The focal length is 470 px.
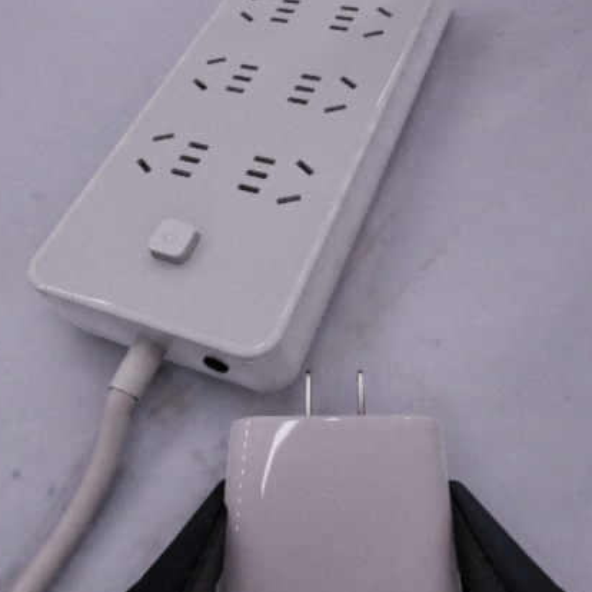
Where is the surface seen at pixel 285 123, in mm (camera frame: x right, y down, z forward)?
(-3, -58, 167)

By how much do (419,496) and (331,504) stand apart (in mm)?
17

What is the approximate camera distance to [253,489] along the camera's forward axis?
89 millimetres

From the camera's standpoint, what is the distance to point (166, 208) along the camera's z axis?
0.15 metres

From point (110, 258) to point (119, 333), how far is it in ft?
0.08

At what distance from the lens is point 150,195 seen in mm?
159

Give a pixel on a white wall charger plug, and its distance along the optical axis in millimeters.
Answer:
[315, 505], 87 millimeters

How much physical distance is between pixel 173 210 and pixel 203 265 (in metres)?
0.03

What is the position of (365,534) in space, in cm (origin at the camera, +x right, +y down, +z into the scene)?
(1.3, 4.5, 8.3)

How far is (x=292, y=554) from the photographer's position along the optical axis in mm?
82

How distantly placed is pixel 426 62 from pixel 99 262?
0.16 meters

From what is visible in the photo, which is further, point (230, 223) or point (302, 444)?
point (230, 223)

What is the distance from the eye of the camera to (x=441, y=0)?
20.3cm

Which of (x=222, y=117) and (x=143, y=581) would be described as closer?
(x=143, y=581)

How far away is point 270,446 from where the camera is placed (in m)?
0.09

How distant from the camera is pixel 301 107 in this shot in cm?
17.0

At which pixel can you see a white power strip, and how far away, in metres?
(269,145), 0.163 metres

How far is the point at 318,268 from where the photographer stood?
0.14 m

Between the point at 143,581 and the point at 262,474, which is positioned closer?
the point at 143,581
